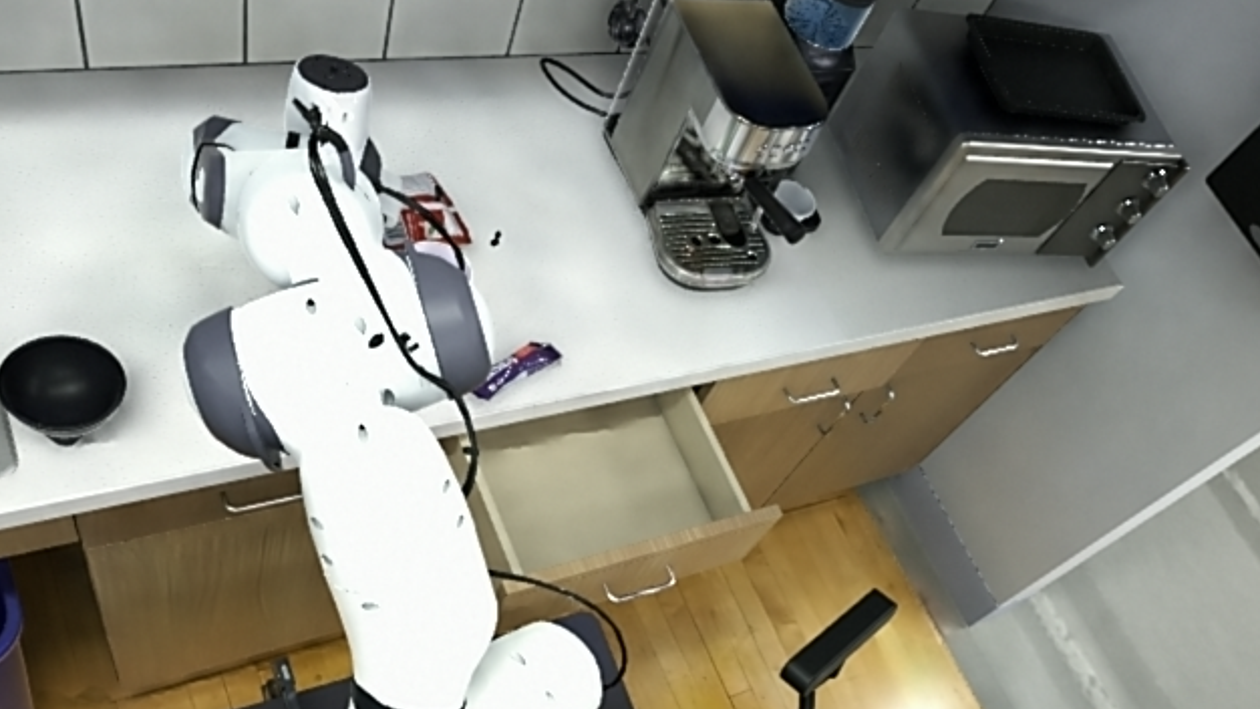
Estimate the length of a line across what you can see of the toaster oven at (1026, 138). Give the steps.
True size ≈ 58.0 cm
Edge pixels: (827, 127), (1177, 148)
Size in the image = √((1177 − 827)² + (148 − 127)²) = 351 px
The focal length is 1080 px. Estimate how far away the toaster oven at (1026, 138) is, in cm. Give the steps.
Distance from the camera = focal length × true size ÷ size in the image = 1080 × 58.0 ÷ 351 = 178.5 cm
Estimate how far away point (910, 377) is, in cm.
207.4
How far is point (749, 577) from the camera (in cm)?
247.3
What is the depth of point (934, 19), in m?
1.739
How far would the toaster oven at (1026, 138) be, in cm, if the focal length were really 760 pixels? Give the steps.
Distance from the camera = focal length × true size ÷ size in the image = 760 × 58.0 ÷ 351 = 125.6 cm
